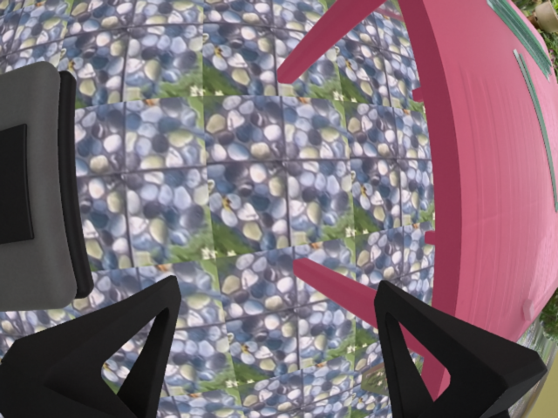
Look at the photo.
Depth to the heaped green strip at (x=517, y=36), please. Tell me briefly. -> Somewhere near 26.2 cm.
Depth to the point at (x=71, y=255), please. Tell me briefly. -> Somewhere near 41.4 cm.
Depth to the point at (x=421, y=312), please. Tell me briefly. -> Somewhere near 7.4 cm.
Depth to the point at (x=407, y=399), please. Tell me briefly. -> Somewhere near 7.6 cm.
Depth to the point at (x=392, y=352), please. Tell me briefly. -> Somewhere near 9.0 cm.
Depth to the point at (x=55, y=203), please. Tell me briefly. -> Somewhere near 36.0 cm.
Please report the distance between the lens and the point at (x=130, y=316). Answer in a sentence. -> I'd estimate 7.1 cm.
